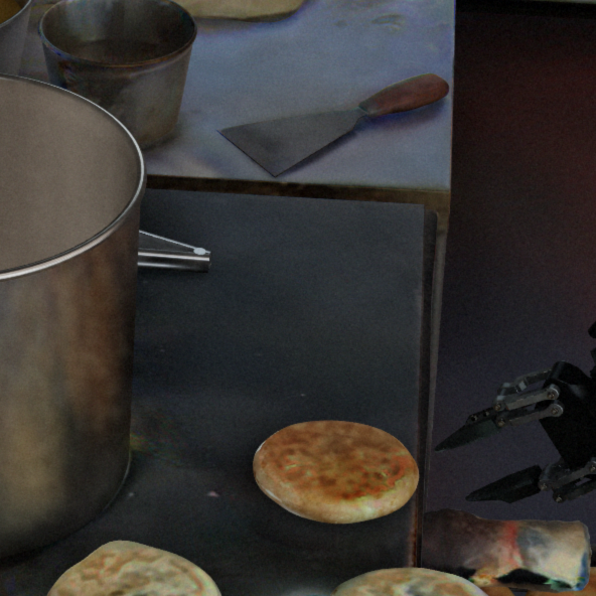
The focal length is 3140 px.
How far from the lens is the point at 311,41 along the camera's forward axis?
2959 mm

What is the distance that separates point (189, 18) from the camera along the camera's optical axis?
110.05 inches

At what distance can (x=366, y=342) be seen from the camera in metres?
2.497

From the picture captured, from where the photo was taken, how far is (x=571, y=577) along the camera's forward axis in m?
2.387

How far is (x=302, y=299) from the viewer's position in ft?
8.355

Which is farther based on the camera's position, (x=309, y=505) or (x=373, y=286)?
(x=373, y=286)

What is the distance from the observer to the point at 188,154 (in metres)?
2.776

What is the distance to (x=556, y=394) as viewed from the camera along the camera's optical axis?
217.3 centimetres

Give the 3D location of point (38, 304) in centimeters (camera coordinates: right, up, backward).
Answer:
(-17.6, -0.4, -213.4)

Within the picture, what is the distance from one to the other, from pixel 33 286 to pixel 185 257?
44.8cm

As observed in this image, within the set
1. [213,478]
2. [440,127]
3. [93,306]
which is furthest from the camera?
[440,127]

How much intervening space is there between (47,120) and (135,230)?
16.3cm

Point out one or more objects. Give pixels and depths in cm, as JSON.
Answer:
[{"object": "steel scraper", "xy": [283, 148], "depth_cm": 278.4}]

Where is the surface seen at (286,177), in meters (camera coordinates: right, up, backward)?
(-0.010, 0.105, -2.749)

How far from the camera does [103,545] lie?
7.312 feet

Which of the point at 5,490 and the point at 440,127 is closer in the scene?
the point at 5,490

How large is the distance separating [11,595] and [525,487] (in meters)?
0.371

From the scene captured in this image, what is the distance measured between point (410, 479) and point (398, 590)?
139mm
